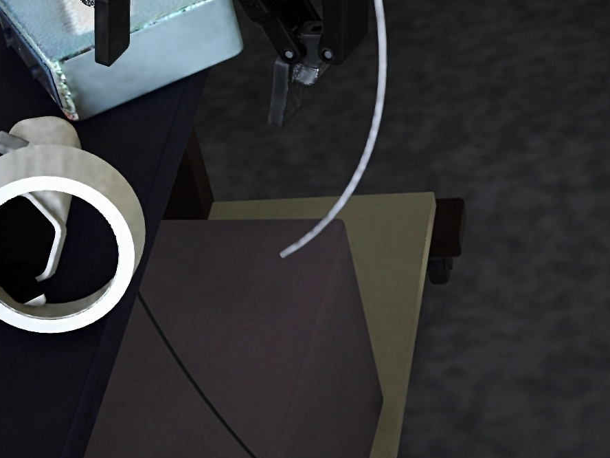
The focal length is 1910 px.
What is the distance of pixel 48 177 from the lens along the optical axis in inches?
34.98

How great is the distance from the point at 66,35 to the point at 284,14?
260 millimetres

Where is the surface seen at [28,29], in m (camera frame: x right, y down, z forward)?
(-0.157, -0.113, 1.079)

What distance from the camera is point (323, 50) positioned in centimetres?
81.7

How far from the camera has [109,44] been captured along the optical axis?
34.46 inches

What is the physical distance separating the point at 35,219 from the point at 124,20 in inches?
4.85

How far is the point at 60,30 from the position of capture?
107.2 cm

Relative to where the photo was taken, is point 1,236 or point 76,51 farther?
point 76,51

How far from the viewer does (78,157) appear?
35.74 inches

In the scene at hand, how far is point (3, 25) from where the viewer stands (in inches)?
44.70

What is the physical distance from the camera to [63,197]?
0.968 metres

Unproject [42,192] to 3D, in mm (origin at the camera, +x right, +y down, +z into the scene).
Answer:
(-132, -18, 957)

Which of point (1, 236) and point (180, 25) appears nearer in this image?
point (1, 236)

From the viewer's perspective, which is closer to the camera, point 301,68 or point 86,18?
point 301,68

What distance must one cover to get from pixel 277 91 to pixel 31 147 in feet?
0.449

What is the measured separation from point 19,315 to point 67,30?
0.217 m

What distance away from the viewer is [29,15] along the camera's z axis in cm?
109.1
